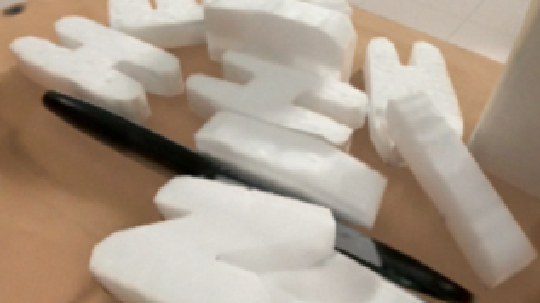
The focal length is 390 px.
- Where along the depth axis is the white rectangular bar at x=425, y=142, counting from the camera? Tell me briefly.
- Maybe 11.9cm.
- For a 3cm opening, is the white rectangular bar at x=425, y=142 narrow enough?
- Yes.
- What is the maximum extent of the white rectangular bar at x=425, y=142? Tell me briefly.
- Approximately 6.0cm.
